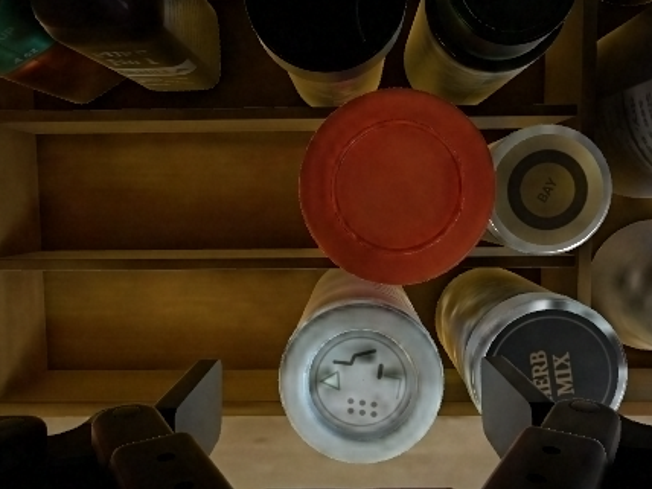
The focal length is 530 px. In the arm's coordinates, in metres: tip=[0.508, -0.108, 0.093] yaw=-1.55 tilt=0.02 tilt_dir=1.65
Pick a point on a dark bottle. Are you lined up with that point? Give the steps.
Dark bottle: at (165, 12)
Going straight down, the gripper lands at: (350, 375)
Offset right in the picture ≈ -0.065 m
Offset up in the picture ≈ 0.117 m
Picture right, in the arm's axes = (cos(yaw), sin(yaw)) = (cos(-1.55), sin(-1.55)) = (0.021, -1.000)
Picture up, in the arm's axes = (-sin(yaw), cos(yaw)) = (1.000, 0.021)
Move = offset right × picture right + offset up × picture up = -0.065 × (0.021, -1.000) + 0.117 × (1.000, 0.021) = (0.116, 0.067) m
Target = tip + move = (0.508, -0.108) + (0.116, 0.067) = (0.624, -0.041) m
Length of the move = √(0.116² + 0.067²) = 0.134 m
Lined up (within 0.02 m)? 0.134 ≥ 0.02, so no
